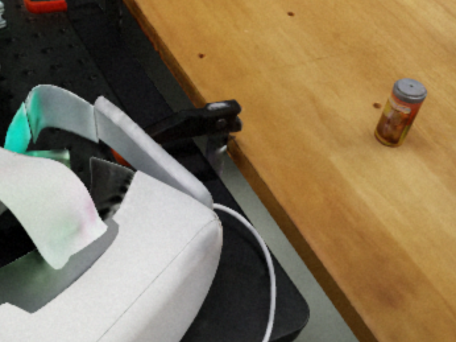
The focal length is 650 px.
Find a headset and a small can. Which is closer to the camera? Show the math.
Headset: pixel (85, 293), depth ≈ 33.1 cm
Small can: pixel (401, 95), depth ≈ 52.6 cm
Compare the depths: 33.1 < 52.6
Closer to the camera: headset
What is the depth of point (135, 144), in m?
0.43
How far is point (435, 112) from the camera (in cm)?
60.4
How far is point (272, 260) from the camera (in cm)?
47.1
